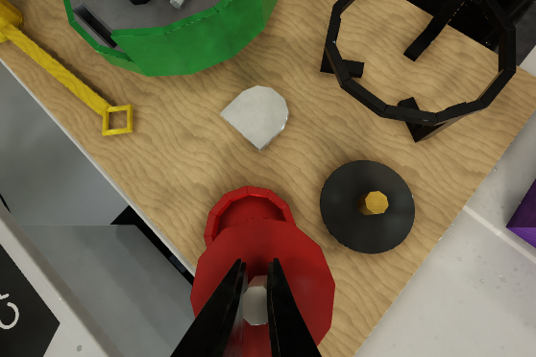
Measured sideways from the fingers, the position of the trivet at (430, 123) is 0.09 m right.
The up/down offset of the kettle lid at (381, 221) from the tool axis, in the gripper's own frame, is 0.02 m down.
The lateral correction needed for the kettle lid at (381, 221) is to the right.
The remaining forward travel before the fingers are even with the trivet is 0.07 m.
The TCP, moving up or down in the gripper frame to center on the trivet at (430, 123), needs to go 0.04 m up.
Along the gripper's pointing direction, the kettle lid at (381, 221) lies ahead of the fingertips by 0.07 m.
